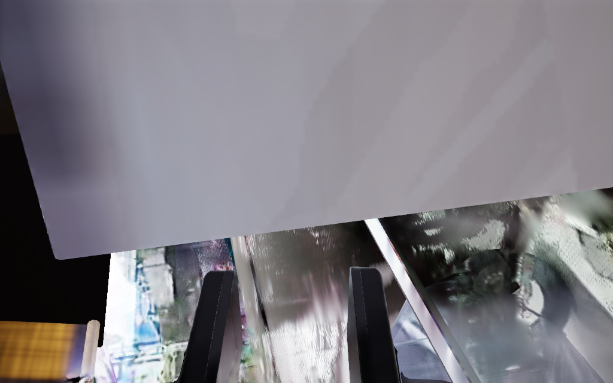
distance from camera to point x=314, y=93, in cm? 8.6 centimeters
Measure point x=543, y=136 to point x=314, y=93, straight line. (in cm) 4.4 centimeters
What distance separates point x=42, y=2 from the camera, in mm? 71 millimeters
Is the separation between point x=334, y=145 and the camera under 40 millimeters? No
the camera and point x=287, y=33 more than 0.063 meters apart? Yes
